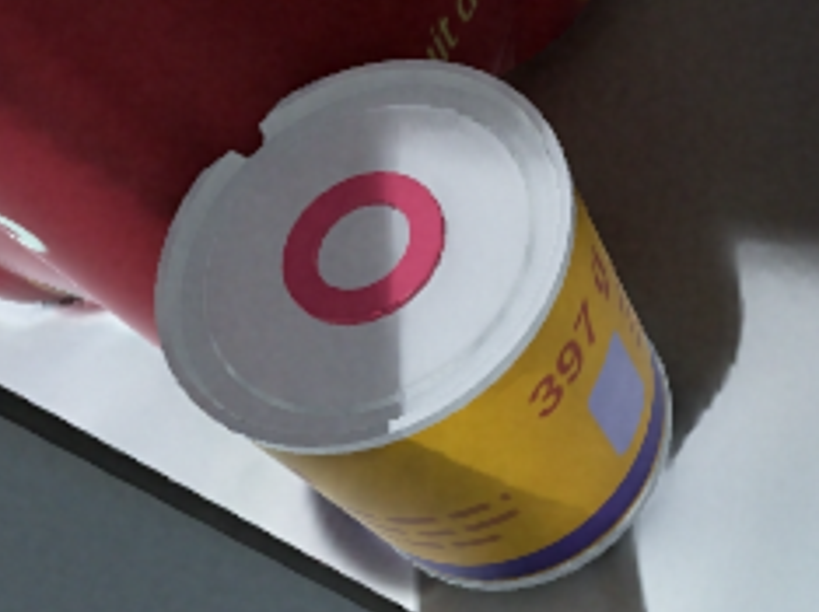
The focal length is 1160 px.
> Measure longest side of the yellow can. Measure in centimetres. Return JSON.
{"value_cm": 10.9}
> With the gripper opened to 5 cm, will the yellow can fit between the fingers? Return JSON.
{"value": false}
